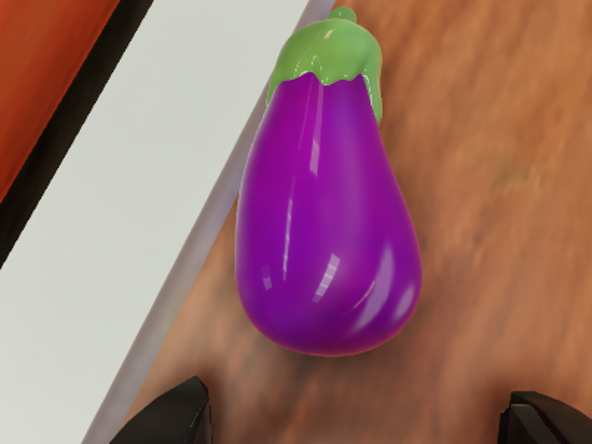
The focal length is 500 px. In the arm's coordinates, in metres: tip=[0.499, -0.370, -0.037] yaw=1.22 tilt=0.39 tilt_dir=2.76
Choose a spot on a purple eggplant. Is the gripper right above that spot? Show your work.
Purple eggplant: pixel (343, 192)
Going straight down, the gripper lands at: (347, 429)
Offset right in the image ≈ -0.002 m
Offset up in the image ≈ 0.047 m
Image right, in the arm's axes = (cos(yaw), sin(yaw)) = (cos(1.22), sin(1.22)) = (0.344, 0.939)
Image up, in the arm's axes = (-sin(yaw), cos(yaw)) = (-0.939, 0.344)
Move = offset right × image right + offset up × image up = -0.002 × (0.344, 0.939) + 0.047 × (-0.939, 0.344) = (-0.045, 0.014) m
Goal = tip + move = (0.499, -0.370) + (-0.045, 0.014) = (0.454, -0.356) m
Length of the move = √((-0.045)² + 0.014²) = 0.047 m
Lined up (within 0.02 m)? 0.047 ≥ 0.02, so no
